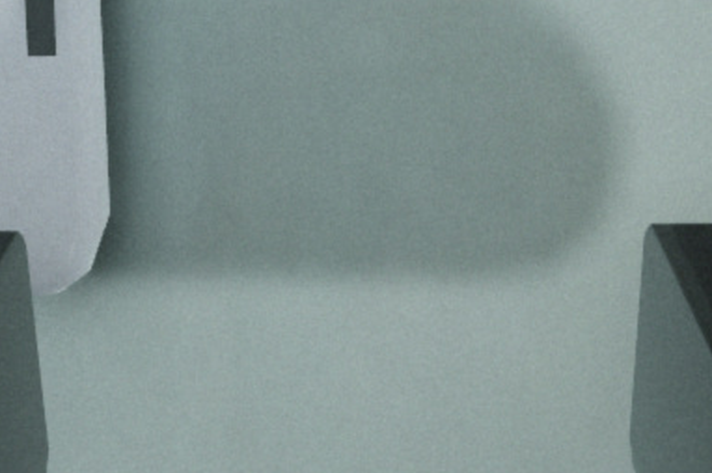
Tell me whether the jaws would still fall short of the spot at column 32, row 243 once pushed 3 centimeters along their axis.
Answer: Yes
Is the spot at column 32, row 243 left or right of the robot hand?
Answer: Left
